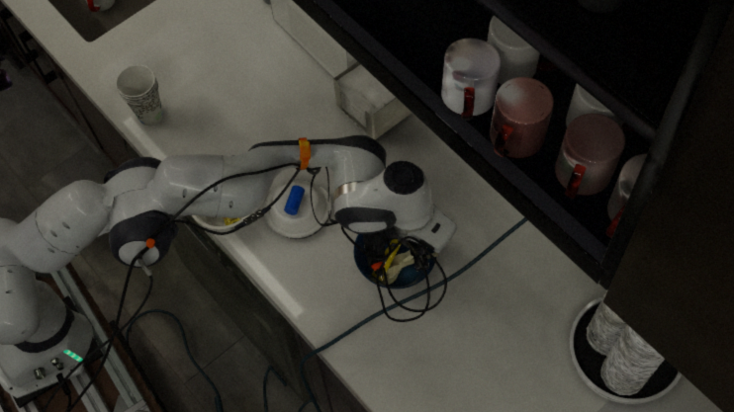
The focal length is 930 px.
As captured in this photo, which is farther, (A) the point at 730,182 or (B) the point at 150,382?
(B) the point at 150,382

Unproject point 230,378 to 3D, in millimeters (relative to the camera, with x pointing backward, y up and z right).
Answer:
(-2797, -523, -411)

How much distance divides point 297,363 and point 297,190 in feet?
1.782

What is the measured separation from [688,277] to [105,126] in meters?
1.911

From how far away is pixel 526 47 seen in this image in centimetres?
134.8

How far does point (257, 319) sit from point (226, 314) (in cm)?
58.0

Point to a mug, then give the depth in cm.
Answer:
(596,151), 126.4 cm

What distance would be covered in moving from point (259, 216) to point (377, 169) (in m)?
0.235

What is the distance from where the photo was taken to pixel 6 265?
1714 mm

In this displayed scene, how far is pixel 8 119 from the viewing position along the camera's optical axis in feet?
10.724

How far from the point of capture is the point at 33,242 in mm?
1630

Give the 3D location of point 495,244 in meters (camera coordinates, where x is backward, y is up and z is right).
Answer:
(-1.841, -0.077, 0.255)

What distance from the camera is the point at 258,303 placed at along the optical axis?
6.928 ft

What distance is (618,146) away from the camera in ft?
4.154

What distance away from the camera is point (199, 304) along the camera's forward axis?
2.913 m

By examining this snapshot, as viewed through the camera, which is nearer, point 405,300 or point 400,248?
point 405,300

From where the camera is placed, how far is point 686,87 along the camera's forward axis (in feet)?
2.938

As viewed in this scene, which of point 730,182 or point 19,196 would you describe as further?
point 19,196
